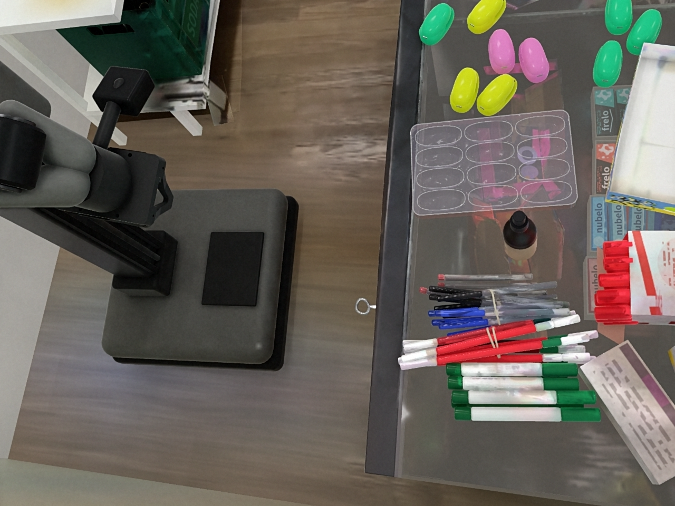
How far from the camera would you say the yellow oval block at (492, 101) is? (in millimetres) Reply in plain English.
Approximately 848 mm.
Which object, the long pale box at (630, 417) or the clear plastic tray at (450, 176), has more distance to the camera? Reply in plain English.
That's the clear plastic tray.
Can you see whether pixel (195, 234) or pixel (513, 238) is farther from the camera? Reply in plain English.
That's pixel (195, 234).
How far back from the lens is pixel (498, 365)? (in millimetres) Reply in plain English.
Depth: 753 mm.
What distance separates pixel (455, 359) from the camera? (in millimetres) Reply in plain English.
The camera is 761 mm from pixel (455, 359).
